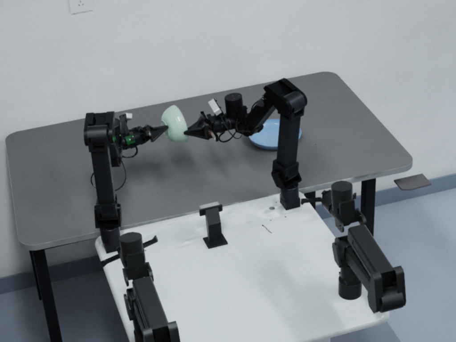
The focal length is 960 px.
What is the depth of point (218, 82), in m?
3.887
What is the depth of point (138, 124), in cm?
372.3
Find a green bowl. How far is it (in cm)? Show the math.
Position in the image: (173, 119)
Edge pixels: (168, 107), (179, 143)
Size in pixels = sqrt((179 - 168)**2 + (143 - 107)**2) = 38 px
True size ~ 12.6 cm
Distance from the camera = focal length * true size / size in pixels = 960 * 12.6 / 38 = 318.3 cm
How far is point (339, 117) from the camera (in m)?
3.691
